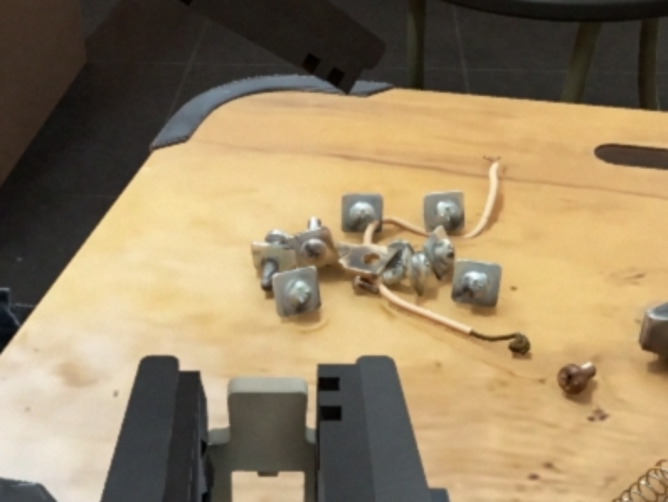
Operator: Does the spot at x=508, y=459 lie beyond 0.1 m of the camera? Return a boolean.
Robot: true
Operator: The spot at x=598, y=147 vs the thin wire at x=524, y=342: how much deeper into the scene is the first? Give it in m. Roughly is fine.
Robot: roughly 0.11 m
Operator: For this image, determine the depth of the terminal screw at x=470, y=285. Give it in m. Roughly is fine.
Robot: roughly 0.29 m
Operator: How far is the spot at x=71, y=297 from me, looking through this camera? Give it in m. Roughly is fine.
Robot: roughly 0.29 m
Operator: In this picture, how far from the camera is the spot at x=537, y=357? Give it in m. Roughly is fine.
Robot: roughly 0.28 m
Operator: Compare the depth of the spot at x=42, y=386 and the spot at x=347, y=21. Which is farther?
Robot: the spot at x=42, y=386
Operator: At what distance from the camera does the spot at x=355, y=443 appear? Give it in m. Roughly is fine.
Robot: roughly 0.09 m
